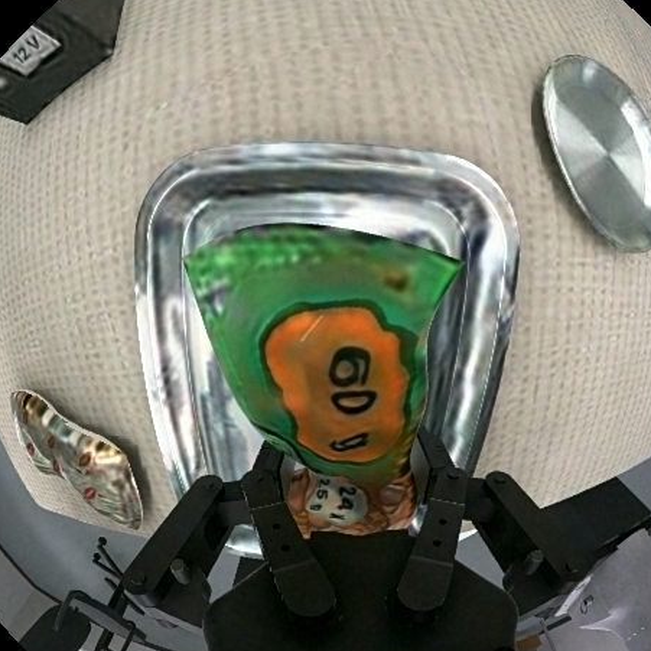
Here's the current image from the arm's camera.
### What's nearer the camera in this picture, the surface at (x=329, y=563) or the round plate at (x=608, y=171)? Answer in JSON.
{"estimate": "surface at (x=329, y=563)"}

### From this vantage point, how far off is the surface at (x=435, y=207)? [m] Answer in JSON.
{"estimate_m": 0.140}

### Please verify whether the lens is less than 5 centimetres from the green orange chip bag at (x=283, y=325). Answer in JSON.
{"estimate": false}

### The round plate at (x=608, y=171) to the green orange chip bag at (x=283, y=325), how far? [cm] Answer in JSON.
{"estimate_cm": 23.2}

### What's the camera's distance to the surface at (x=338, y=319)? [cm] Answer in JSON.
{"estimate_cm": 9.9}

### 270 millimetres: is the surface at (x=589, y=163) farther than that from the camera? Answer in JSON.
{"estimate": false}

